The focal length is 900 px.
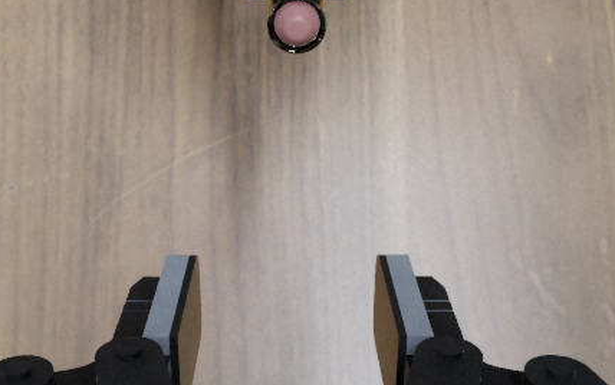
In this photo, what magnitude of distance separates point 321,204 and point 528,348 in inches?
3.96

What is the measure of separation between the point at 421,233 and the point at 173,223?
10.2 centimetres

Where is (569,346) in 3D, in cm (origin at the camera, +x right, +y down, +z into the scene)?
(10.4, 6.1, 35.8)

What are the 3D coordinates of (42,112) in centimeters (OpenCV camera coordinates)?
(-11.2, -3.4, 37.6)

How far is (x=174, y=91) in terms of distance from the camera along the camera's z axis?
38.0 centimetres

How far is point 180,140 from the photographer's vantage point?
1.230 feet

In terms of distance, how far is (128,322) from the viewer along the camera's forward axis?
17.7 cm

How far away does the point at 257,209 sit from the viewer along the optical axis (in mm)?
368

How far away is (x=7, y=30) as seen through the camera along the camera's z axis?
0.385 metres

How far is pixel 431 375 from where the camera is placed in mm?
153

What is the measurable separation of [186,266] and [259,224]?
0.575ft

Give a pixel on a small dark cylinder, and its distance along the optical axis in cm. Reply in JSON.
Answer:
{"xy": [296, 15], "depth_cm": 22.3}

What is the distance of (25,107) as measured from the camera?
14.82 inches

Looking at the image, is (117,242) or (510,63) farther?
(510,63)

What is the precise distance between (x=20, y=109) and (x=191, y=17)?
0.271ft

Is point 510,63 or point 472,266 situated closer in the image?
point 472,266

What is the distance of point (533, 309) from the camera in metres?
0.361
